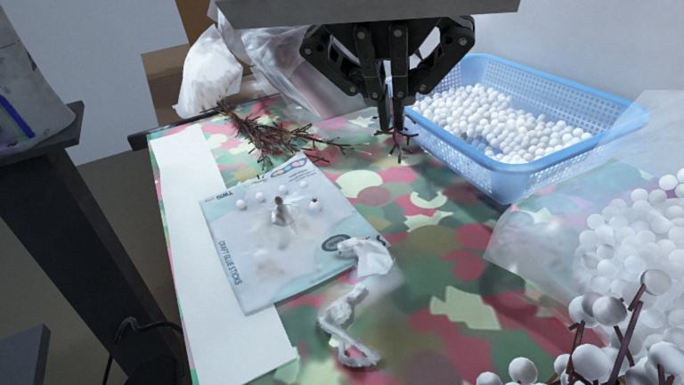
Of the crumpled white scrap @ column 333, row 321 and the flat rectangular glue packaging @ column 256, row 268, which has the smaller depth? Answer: the crumpled white scrap
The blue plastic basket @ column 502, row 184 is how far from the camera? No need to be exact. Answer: about 38 cm
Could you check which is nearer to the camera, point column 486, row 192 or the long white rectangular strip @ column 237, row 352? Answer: the long white rectangular strip @ column 237, row 352
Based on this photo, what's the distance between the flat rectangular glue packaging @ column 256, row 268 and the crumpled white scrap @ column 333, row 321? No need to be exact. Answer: about 10 cm
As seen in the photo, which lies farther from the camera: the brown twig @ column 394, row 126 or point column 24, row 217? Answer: point column 24, row 217
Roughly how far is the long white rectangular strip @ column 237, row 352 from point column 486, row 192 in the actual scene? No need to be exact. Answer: about 28 cm
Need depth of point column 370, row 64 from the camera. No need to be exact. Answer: about 29 cm
